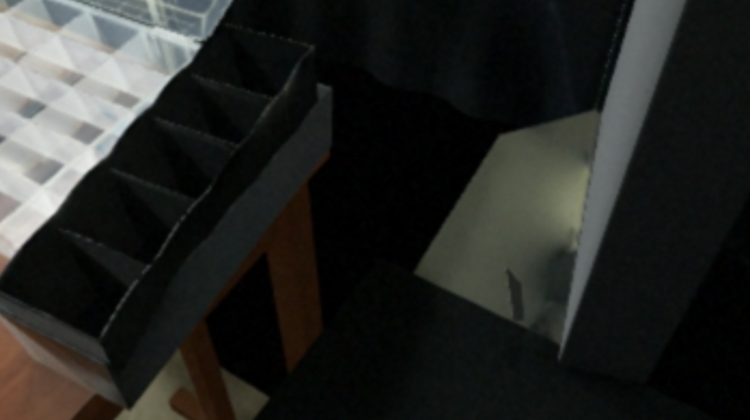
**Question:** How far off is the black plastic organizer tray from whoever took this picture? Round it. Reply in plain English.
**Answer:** The camera is separated from the black plastic organizer tray by 50 cm.

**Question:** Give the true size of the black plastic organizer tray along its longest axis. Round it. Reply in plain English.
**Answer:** Measured along its longest side, the black plastic organizer tray is about 29 cm.

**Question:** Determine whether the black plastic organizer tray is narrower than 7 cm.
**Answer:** No

